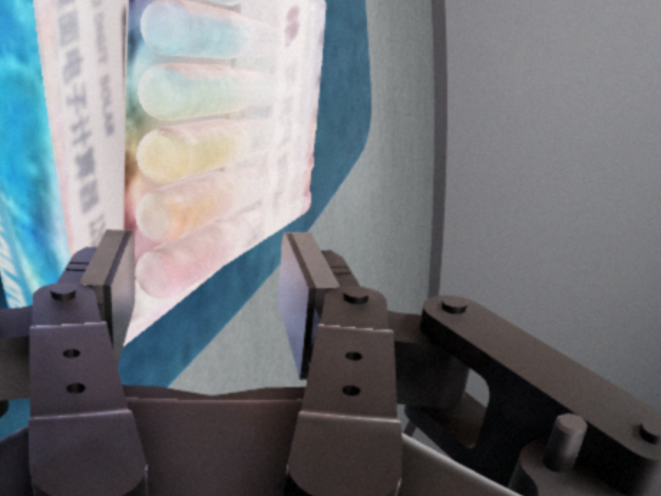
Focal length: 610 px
### depth of pixel x=532, y=473
84 millimetres

### Roughly how far is pixel x=363, y=333 from pixel x=600, y=456 in the actual scene?
41 millimetres

### How far is pixel x=363, y=333 from where the picture was taken?
96 millimetres

### camera to pixel x=600, y=456 distance pls
81 millimetres

### What distance separates pixel x=263, y=105 from the camera?
185 millimetres

### How far does pixel x=182, y=98 lie from the point of view of this shot?
133 millimetres

